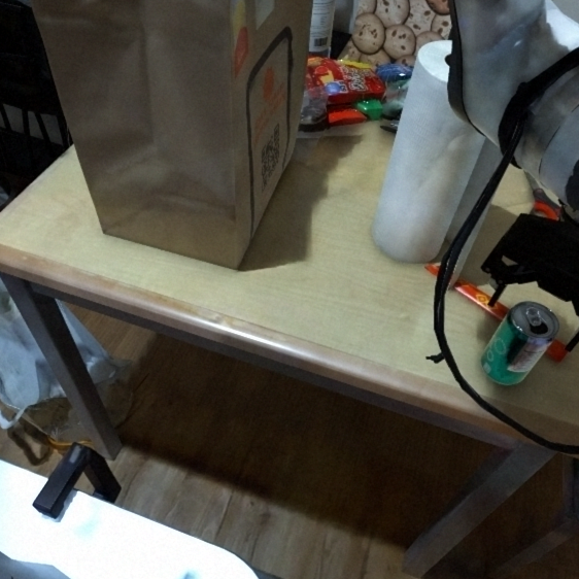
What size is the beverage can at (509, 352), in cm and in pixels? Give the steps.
True size ~ 11.1 cm
Edges: (489, 378), (546, 306)
Size in the image = sqrt((546 - 489)**2 + (378 - 306)**2) = 92 px
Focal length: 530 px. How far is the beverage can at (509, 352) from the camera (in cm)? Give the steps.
Depth = focal length * true size / size in the image = 530 * 11.1 / 92 = 63.9 cm
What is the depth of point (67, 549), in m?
0.470
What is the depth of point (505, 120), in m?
0.375
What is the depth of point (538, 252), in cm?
43.8
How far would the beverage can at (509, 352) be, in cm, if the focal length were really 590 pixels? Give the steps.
Depth = focal length * true size / size in the image = 590 * 11.1 / 92 = 71.2 cm
